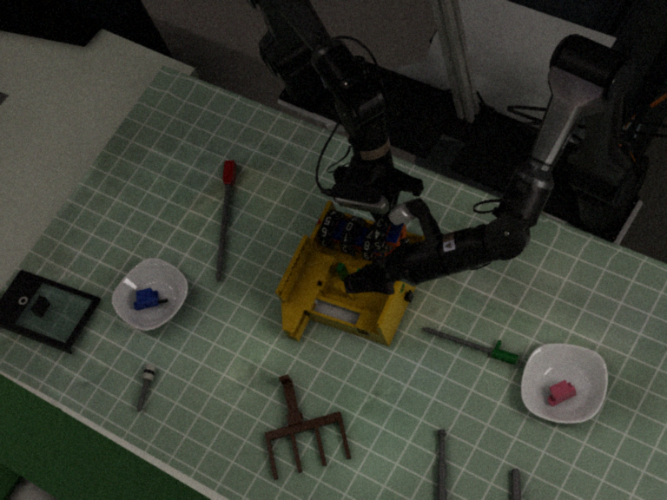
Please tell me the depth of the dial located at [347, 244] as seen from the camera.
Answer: 1.92 meters, roughly.
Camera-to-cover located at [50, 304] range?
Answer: 2.06 meters, roughly.
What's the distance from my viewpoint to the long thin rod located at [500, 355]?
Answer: 1.81 meters from the camera.
